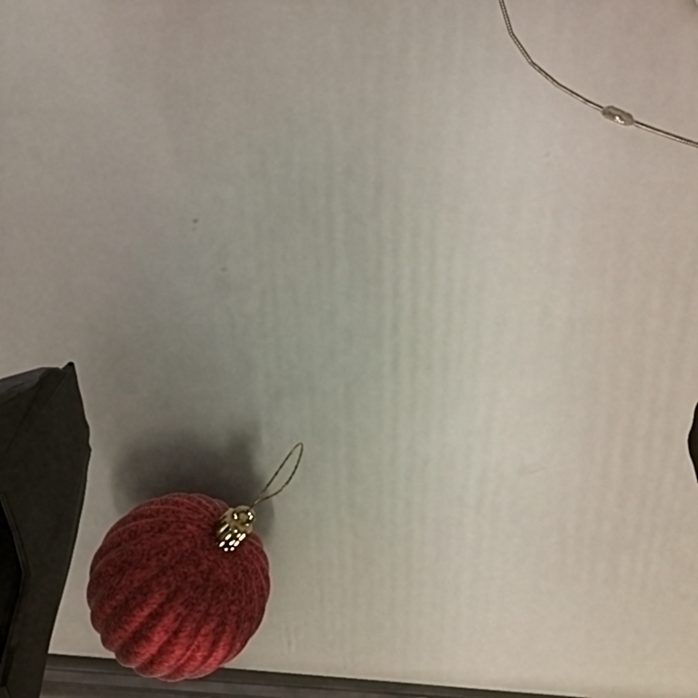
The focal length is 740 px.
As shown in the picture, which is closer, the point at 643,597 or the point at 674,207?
the point at 674,207

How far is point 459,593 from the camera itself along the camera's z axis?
0.269 meters

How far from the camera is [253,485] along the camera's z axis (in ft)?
0.836

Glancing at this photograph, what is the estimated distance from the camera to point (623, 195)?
0.192m

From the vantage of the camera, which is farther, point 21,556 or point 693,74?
point 693,74

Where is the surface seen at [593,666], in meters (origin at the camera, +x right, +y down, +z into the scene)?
(0.093, 0.120, 0.279)

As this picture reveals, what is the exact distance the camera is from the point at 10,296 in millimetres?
229

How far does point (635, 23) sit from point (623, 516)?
0.151m

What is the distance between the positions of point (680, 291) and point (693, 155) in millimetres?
37

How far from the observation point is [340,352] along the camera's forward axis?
8.86 inches

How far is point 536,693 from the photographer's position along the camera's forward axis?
0.304 metres

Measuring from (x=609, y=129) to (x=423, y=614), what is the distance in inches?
7.22

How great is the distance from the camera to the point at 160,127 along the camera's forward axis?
0.198m

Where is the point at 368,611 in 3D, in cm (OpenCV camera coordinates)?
(0.7, 9.9, 27.8)

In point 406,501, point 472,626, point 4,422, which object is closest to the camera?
point 4,422

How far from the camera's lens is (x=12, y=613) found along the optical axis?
0.258 ft

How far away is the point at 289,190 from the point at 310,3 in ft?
0.155
